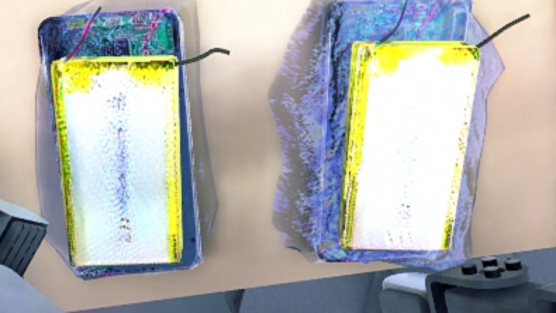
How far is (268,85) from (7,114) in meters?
0.15

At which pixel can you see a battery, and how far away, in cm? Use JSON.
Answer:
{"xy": [133, 174], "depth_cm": 27.7}

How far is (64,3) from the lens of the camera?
0.29m

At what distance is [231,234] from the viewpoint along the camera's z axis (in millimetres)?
347

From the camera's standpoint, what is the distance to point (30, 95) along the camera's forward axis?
0.30 m

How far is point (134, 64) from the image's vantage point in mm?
259

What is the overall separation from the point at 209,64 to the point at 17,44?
0.351 feet

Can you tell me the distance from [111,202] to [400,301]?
166mm

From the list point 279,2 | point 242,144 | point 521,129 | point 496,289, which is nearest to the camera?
point 496,289

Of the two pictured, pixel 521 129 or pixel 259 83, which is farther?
pixel 521 129

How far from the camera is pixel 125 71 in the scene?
0.26m

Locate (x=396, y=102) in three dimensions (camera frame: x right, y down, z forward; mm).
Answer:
(58, -27, 285)

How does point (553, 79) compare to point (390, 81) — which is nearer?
point (390, 81)

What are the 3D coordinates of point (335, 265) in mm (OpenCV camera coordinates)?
(36, 69, 365)

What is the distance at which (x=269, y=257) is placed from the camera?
1.168 feet

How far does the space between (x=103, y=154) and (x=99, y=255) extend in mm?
57

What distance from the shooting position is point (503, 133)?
35.0 centimetres

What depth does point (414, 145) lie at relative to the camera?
29.4cm
